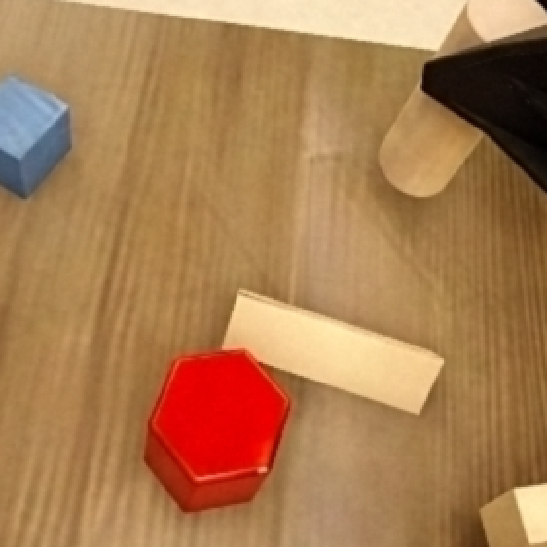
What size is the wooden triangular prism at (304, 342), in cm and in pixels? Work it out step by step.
Real size ≈ 7.5 cm
Edge pixels: (230, 318), (431, 385)
Size in pixels = sqrt((431 - 230)^2 + (385 - 318)^2) = 212 px
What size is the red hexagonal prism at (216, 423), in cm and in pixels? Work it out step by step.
Real size ≈ 5.6 cm
Edge pixels: (187, 513), (242, 348)
Size in pixels = sqrt((242 - 187)^2 + (513 - 348)^2) = 174 px
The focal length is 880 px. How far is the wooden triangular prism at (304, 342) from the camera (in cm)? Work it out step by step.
Distance from the camera = focal length * real size / size in pixels = 880 * 7.5 / 212 = 31.1 cm
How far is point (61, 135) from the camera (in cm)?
33.5
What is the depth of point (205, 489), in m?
0.258
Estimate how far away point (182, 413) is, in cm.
26.1
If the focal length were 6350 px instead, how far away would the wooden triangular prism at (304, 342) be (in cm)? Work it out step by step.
Distance from the camera = focal length * real size / size in pixels = 6350 * 7.5 / 212 = 224.6 cm
